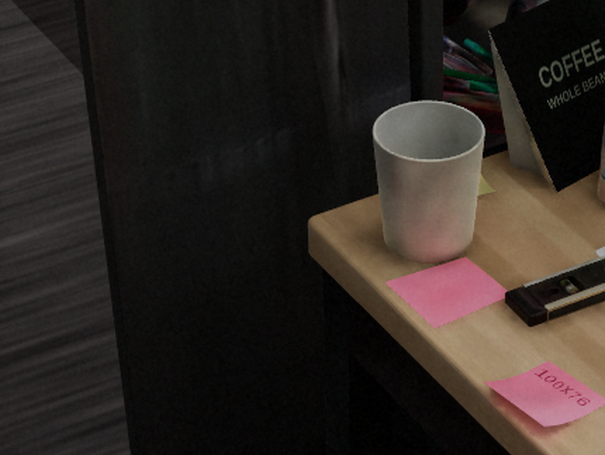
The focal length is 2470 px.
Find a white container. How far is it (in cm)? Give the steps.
Location: (422, 158)
Opposite edges: (429, 101), (429, 263)
Size in pixels = 263 - 101 = 162 px
True size ≈ 14.5 cm
Distance from the camera = focal length × true size / size in pixels = 2470 × 14.5 / 162 = 221.1 cm
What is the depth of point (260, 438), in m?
2.71
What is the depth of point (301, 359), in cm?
269.8
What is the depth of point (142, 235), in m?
2.45
